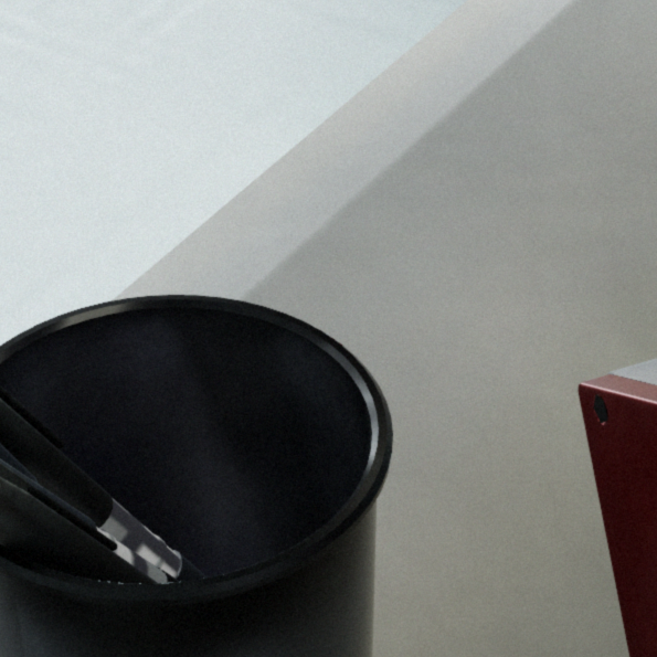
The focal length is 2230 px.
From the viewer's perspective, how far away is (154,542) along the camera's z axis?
462 mm

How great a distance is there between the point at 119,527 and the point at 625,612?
4.52 inches

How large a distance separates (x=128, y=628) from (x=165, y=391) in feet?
0.267

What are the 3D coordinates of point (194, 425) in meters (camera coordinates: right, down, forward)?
(-0.029, 0.021, 0.481)

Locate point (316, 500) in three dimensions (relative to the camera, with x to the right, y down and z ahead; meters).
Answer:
(-0.003, 0.037, 0.477)

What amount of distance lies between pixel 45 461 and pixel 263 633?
5.9cm

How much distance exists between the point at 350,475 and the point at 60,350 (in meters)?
0.065

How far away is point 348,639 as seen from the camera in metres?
0.436

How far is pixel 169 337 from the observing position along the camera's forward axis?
467mm

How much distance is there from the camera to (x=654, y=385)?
0.369m

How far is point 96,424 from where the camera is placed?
475mm

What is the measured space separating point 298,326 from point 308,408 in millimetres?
19

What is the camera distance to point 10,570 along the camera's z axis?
402 millimetres

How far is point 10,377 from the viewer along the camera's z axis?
0.452m

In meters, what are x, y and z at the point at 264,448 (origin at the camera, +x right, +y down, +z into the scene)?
(-0.014, 0.026, 0.479)

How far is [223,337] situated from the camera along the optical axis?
0.465 metres

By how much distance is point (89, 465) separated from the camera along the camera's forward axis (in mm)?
481
